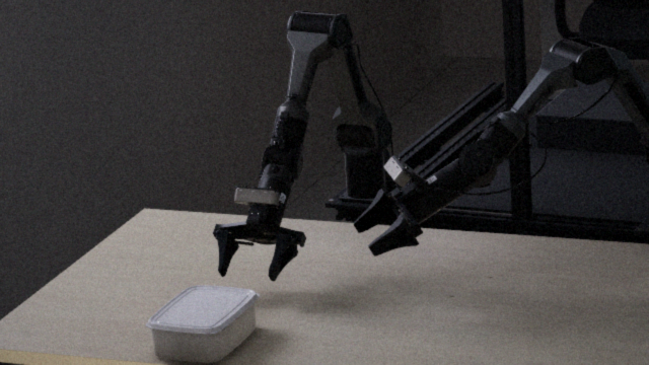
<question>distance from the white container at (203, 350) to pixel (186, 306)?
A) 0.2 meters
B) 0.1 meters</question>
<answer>B) 0.1 meters</answer>
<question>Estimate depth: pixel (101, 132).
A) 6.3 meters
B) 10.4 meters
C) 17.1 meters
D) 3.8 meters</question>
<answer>A) 6.3 meters</answer>
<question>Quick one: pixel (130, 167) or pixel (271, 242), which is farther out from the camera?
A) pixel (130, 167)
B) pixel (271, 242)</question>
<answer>A) pixel (130, 167)</answer>
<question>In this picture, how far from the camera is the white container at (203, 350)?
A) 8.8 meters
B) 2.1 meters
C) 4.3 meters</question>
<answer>C) 4.3 meters</answer>
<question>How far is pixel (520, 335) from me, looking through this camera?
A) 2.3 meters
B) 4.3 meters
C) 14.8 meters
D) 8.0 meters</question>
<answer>B) 4.3 meters</answer>
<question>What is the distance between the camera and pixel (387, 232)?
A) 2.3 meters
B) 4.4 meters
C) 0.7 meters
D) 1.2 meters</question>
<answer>B) 4.4 meters</answer>
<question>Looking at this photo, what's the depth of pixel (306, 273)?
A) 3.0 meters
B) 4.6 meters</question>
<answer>B) 4.6 meters</answer>
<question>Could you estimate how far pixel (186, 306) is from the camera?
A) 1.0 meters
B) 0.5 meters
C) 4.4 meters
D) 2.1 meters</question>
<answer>C) 4.4 meters</answer>
